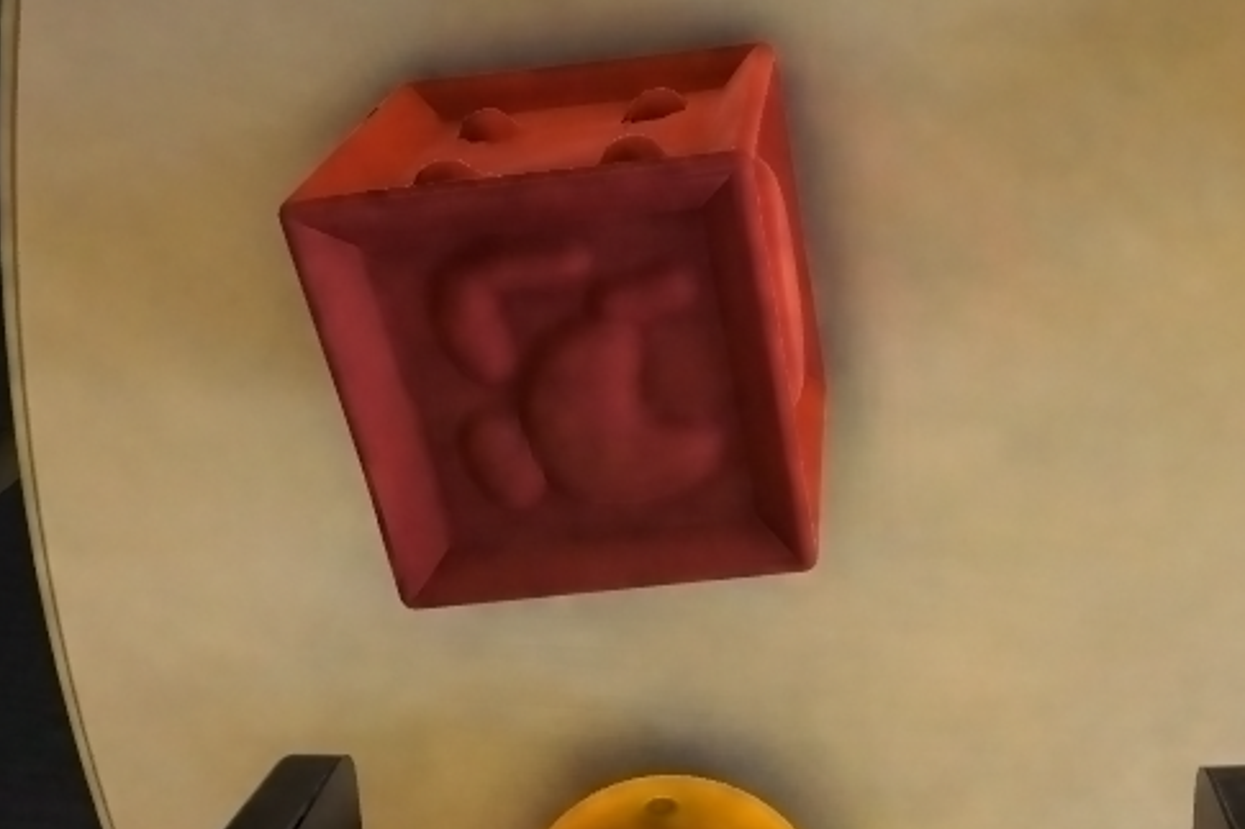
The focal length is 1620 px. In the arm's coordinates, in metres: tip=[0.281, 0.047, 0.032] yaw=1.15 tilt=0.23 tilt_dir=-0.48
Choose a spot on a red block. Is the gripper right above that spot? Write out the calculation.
Red block: at (632, 411)
Where the gripper would land: (812, 415)
Offset right in the image ≈ -0.019 m
Offset up in the image ≈ 0.026 m
Image right, in the arm's axes = (cos(yaw), sin(yaw)) = (cos(1.15), sin(1.15)) = (0.408, 0.913)
Image up, in the arm's axes = (-sin(yaw), cos(yaw)) = (-0.913, 0.408)
Move = offset right * image right + offset up * image up = -0.019 * (0.408, 0.913) + 0.026 * (-0.913, 0.408) = (-0.031, -0.007) m
Goal = tip + move = (0.281, 0.047) + (-0.031, -0.007) = (0.250, 0.040) m
Distance to move = sqrt((-0.031)^2 + (-0.007)^2) = 0.032 m
Lined up (within 0.02 m)? 0.032 >= 0.02, so no
